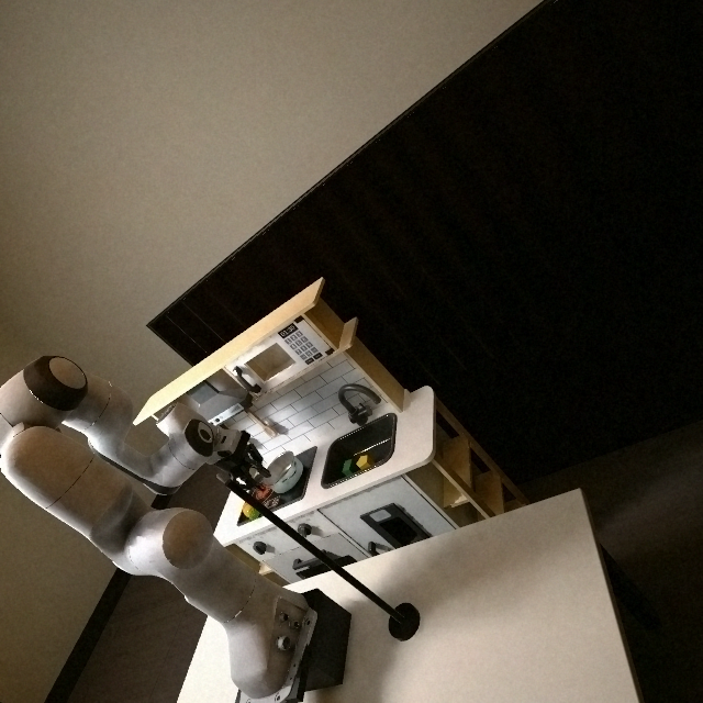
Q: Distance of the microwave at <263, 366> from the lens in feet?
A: Maybe 4.3ft.
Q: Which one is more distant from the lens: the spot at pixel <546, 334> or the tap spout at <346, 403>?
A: the spot at pixel <546, 334>
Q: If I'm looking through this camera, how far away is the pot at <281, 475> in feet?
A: Somewhere near 5.0ft.
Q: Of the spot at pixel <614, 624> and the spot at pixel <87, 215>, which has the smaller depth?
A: I'd say the spot at pixel <614, 624>.
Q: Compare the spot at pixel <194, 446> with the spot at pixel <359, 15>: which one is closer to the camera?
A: the spot at pixel <194, 446>
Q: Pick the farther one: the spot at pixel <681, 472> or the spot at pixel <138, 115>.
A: Looks like the spot at pixel <138, 115>.
